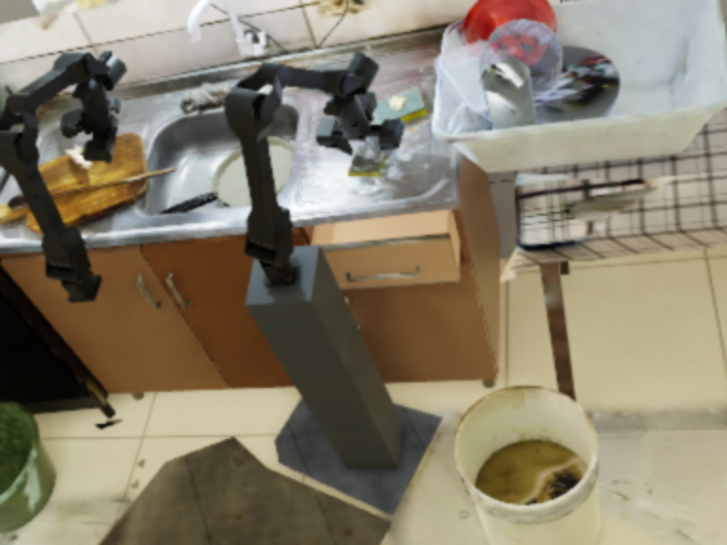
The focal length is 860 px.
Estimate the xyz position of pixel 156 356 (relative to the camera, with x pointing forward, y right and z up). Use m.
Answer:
(2.357, -0.577, -0.235)

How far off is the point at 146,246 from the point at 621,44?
1149 millimetres

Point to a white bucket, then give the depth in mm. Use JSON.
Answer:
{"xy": [504, 455], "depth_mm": 2056}

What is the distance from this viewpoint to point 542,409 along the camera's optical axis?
6.435 feet

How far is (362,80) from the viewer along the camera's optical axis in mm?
1715

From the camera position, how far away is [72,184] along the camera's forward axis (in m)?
2.087

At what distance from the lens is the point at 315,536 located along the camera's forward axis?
2189 mm

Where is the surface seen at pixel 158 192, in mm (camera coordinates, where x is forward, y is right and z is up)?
(2154, -521, 205)

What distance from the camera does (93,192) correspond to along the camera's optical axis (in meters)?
2.053

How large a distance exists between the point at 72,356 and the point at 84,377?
0.081 m

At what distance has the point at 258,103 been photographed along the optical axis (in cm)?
147.3

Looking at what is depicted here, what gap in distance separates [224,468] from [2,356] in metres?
0.695

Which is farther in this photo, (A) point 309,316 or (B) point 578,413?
(B) point 578,413

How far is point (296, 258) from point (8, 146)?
59.4 cm

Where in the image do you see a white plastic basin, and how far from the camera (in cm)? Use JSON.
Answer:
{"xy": [657, 106], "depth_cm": 189.8}

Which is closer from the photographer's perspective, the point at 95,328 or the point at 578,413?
the point at 578,413

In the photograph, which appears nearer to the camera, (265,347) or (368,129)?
(368,129)

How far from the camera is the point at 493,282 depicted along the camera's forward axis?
230.9 centimetres

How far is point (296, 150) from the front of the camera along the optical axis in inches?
78.53
